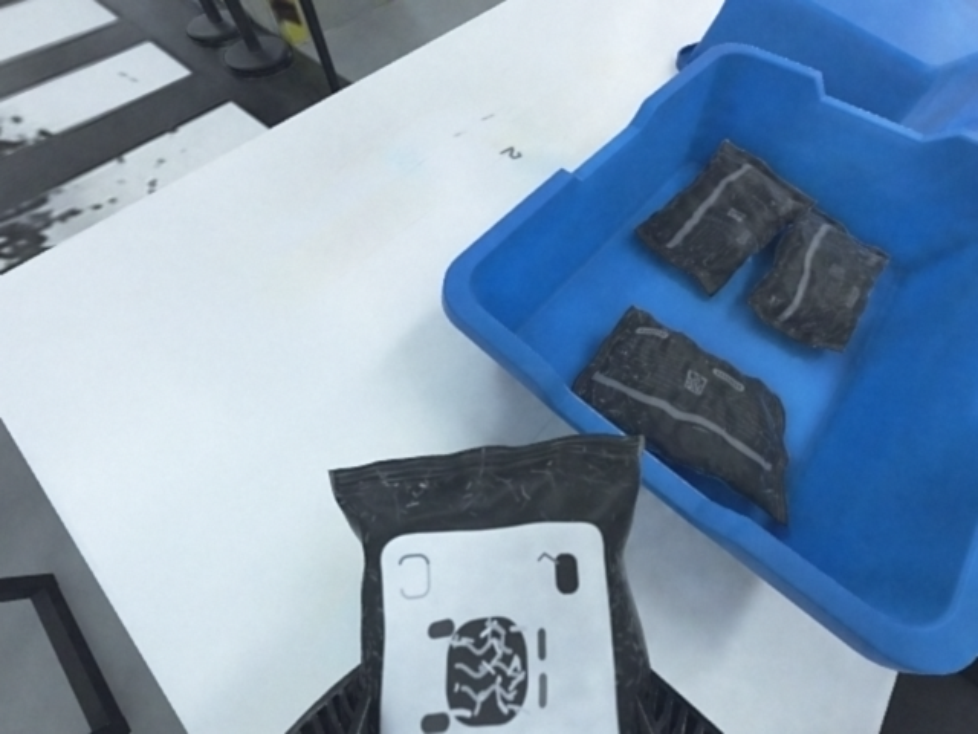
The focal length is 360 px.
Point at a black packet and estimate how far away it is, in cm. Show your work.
Location: (446, 630)
Opposite edges: (360, 591), (629, 582)
Apparent size = √((629 − 360)² + (591 − 582)²) = 269 px
Physical size ≈ 7.0 cm
Distance = focal length × physical size / apparent size = 360 × 7.0 / 269 = 9.4 cm
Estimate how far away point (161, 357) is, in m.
0.243
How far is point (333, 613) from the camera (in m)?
0.183
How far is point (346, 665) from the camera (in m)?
0.175
